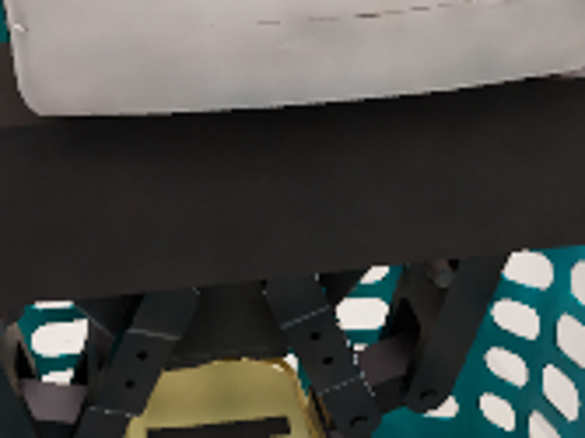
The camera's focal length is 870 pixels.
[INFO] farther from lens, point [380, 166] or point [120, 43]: Point [380, 166].
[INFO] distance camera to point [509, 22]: 9.0 cm.
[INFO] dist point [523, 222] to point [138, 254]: 5.0 cm.
